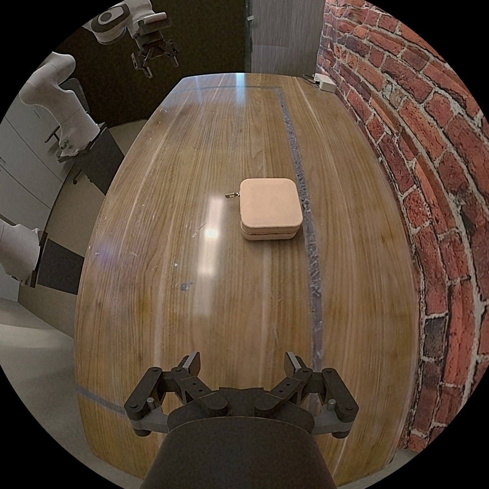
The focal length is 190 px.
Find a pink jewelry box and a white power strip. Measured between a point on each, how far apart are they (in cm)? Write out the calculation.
Pink jewelry box: pixel (264, 204), depth ≈ 29.0 cm
White power strip: pixel (328, 82), depth ≈ 54.3 cm
Offset across the image ≈ 72.4 cm
Depth offset = 54.3 − 29.0 = 25.3 cm
Total distance = √(offset across the image² + depth offset²) = √(72.4² + 25.3²) = 76.7 cm
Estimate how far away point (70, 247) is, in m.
1.257
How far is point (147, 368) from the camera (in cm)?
24.1
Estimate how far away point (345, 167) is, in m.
0.394
